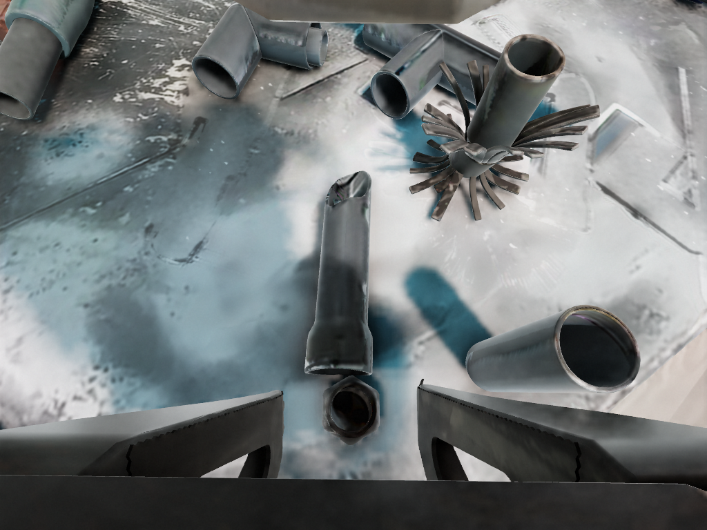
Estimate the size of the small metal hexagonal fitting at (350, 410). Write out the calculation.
True size ≈ 2.3 cm
Opposite edges: (322, 410), (379, 410)
Apparent size = 379 - 322 = 57 px
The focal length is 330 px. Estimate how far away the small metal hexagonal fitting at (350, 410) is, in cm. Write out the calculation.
Distance from the camera = focal length * true size / apparent size = 330 * 2.3 / 57 = 13.3 cm
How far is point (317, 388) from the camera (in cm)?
14.6
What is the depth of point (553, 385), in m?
0.09
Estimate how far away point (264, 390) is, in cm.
14.6
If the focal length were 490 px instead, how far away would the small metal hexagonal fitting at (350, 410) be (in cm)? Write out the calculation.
Distance from the camera = focal length * true size / apparent size = 490 * 2.3 / 57 = 19.8 cm
